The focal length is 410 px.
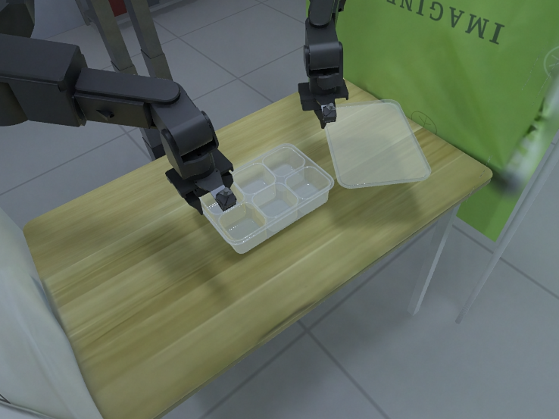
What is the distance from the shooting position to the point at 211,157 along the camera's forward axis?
0.675m

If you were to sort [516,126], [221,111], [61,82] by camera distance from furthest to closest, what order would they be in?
[221,111] → [516,126] → [61,82]

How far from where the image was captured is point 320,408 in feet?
4.439

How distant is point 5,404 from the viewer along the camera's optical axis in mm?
410

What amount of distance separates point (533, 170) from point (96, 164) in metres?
2.070

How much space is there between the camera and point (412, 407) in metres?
1.333

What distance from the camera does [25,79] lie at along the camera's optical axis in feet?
1.870

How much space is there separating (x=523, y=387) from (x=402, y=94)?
1.047 metres

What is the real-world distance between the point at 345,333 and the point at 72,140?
75.42 inches

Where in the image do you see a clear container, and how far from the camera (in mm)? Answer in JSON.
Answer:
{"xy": [250, 218], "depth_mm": 938}

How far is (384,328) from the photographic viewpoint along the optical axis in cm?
151.2

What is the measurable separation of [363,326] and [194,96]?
1.796 meters

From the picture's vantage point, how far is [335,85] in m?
0.835

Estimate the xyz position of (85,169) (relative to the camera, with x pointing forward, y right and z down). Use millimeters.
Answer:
(2222, -1053, -218)

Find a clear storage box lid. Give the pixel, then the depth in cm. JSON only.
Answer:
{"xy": [377, 138], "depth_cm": 90.5}

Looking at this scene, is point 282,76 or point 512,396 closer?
point 512,396

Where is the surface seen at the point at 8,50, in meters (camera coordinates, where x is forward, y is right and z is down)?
(0.584, -0.387, -0.227)

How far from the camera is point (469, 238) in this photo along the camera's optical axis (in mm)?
1738
